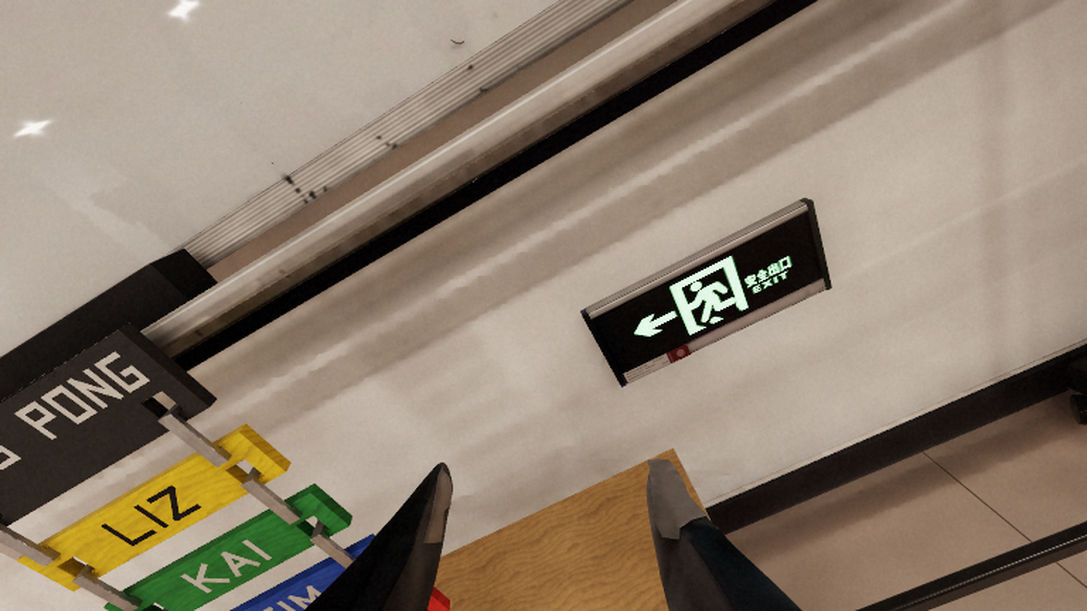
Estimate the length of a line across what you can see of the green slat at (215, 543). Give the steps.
Real size ≈ 15.1 cm
Edges: (106, 602), (319, 487)
Size in the image = √((319 − 106)² + (602 − 487)²) = 242 px
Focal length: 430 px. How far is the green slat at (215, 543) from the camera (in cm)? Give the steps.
Distance = focal length × real size ÷ size in the image = 430 × 15.1 ÷ 242 = 26.8 cm
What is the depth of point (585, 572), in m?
0.381
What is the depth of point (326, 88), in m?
0.248
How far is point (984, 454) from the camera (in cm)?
84.4
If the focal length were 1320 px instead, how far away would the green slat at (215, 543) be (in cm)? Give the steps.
Distance = focal length × real size ÷ size in the image = 1320 × 15.1 ÷ 242 = 82.4 cm
